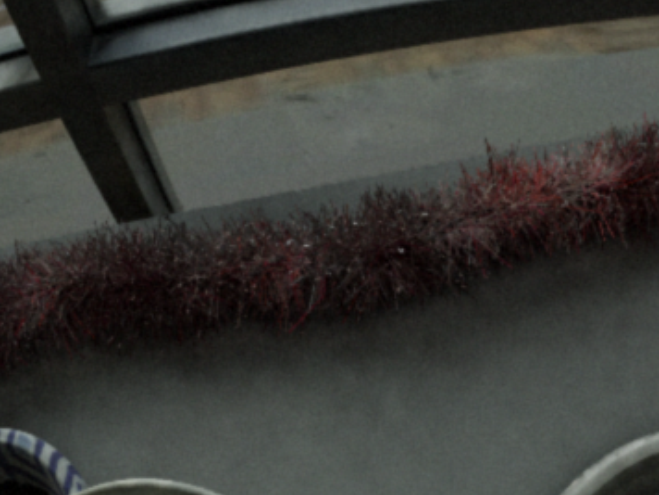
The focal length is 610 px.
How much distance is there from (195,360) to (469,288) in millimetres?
176

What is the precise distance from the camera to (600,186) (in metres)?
0.373

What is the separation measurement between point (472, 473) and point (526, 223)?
0.153 m

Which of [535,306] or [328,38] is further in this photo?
[328,38]

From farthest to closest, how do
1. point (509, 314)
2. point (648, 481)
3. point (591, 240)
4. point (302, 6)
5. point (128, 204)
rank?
1. point (128, 204)
2. point (302, 6)
3. point (591, 240)
4. point (509, 314)
5. point (648, 481)

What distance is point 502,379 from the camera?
0.343m

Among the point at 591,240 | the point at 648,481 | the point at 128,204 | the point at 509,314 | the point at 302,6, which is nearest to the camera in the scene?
the point at 648,481

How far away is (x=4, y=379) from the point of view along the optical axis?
0.365 m

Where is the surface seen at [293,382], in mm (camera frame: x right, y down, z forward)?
(-21, 80, 353)

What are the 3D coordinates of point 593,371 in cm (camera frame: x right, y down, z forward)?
(15.7, 7.6, 33.8)

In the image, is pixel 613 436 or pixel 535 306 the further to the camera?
pixel 535 306

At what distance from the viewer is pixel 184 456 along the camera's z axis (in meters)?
0.330

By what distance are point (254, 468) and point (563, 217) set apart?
248 mm

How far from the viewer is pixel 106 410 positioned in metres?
0.349

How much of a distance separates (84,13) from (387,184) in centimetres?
29.7

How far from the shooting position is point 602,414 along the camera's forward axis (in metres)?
0.322

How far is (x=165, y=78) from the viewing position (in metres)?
0.482

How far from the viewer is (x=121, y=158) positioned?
54.4 centimetres

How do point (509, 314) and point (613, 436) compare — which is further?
point (509, 314)

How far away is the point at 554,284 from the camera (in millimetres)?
375

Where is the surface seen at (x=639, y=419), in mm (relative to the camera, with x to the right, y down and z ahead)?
(181, 102, 317)

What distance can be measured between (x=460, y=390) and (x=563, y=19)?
13.95 inches

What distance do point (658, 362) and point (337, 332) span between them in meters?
0.201
